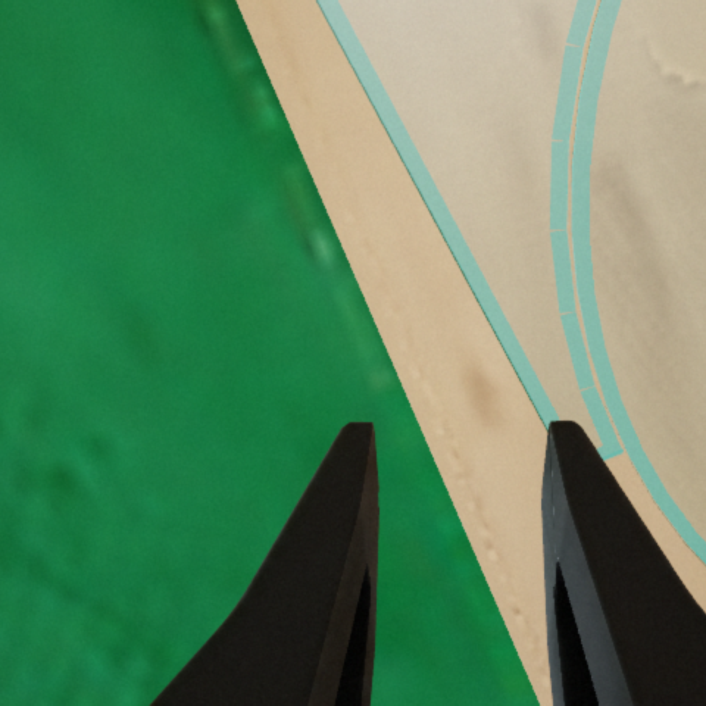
Input: Does reaching point x=331, y=131 mean moving the hand left or right?
Output: left
Input: Quick check: fingertips to point x=391, y=274, along the approach axis, how far? No need to be exact.
Output: about 3 centimetres
Input: How much lateral travel brings the tool tip in line with point x=391, y=274? No need to be exact.
Output: left 1 centimetre
Input: After going 2 centimetres forward, am I still short of point x=331, y=131? Return a boolean.
Output: true
Input: Would point x=412, y=258 remain out ahead of the end effector after it moves 1.8 centimetres forward? Return a boolean.
Output: true
